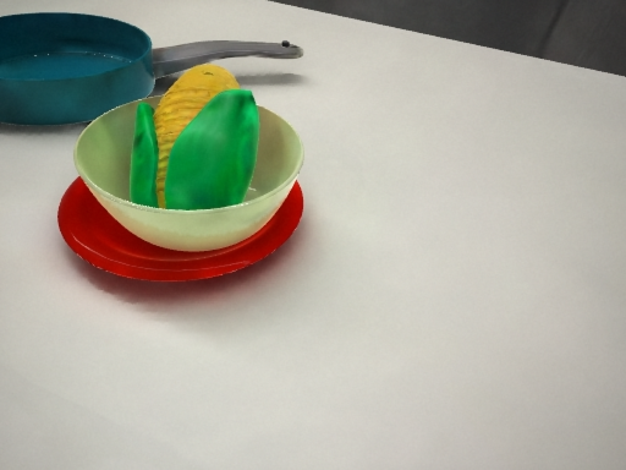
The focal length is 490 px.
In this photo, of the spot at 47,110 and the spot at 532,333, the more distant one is the spot at 47,110.
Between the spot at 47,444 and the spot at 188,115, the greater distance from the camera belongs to the spot at 188,115.
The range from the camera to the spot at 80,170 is 161 mm.
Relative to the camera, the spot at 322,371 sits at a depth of 158 mm.
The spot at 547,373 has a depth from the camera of 165 mm.
